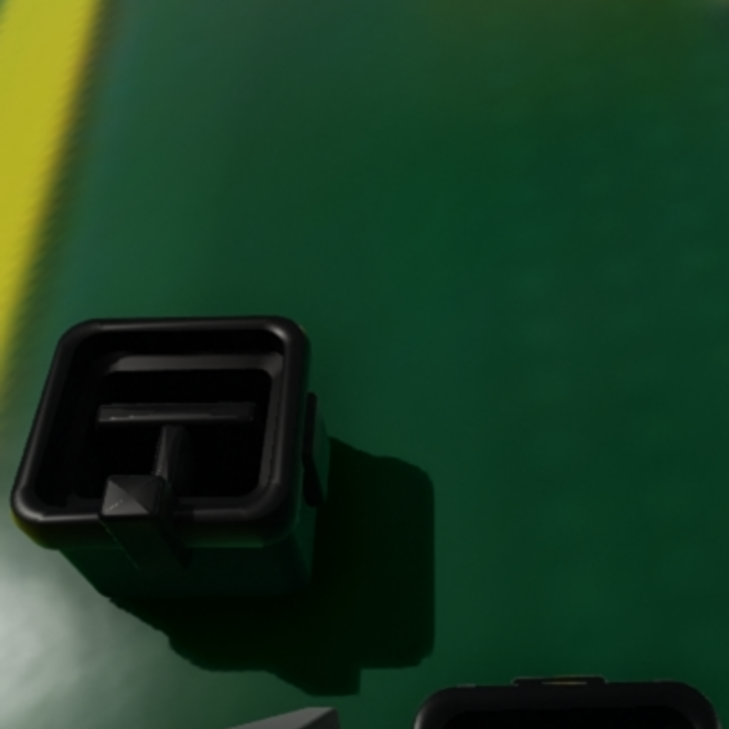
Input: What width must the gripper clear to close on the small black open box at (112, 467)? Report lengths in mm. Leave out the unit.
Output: 33
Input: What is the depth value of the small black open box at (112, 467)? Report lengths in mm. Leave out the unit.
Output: 105
